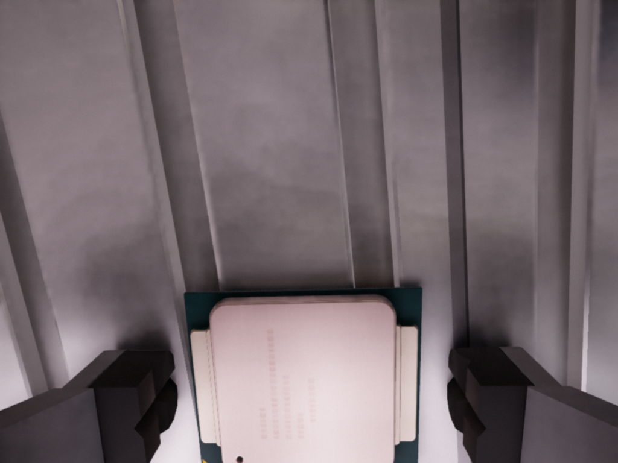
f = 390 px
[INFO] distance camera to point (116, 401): 0.073 metres.
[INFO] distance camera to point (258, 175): 0.081 metres.
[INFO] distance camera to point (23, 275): 0.096 metres.
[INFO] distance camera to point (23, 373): 0.093 metres.
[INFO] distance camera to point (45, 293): 0.097 metres.
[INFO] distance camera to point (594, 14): 0.074 metres.
